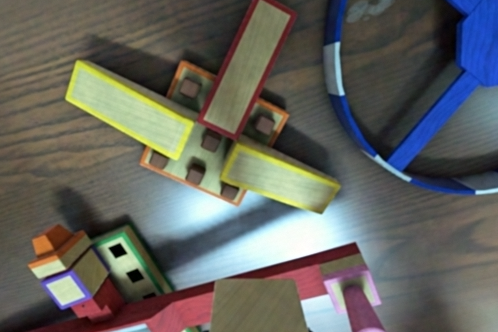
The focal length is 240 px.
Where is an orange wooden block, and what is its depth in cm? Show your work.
Position in the image: (60, 255)
Endpoints: (43, 231), (69, 266)
Apparent size = √((69 − 43)² + (266 − 231)²) = 44 px
Actual size ≈ 3.8 cm
Distance from the camera = focal length × actual size / apparent size = 240 × 3.8 / 44 = 20.7 cm
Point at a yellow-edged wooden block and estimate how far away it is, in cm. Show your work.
Position in the image: (116, 104)
Endpoints: (70, 81), (190, 138)
Apparent size = √((190 − 70)² + (138 − 81)²) = 133 px
Actual size ≈ 9.8 cm
Distance from the camera = focal length × actual size / apparent size = 240 × 9.8 / 133 = 17.7 cm
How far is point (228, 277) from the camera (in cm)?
20.7
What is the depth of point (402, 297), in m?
0.267
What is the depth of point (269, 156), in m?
0.177
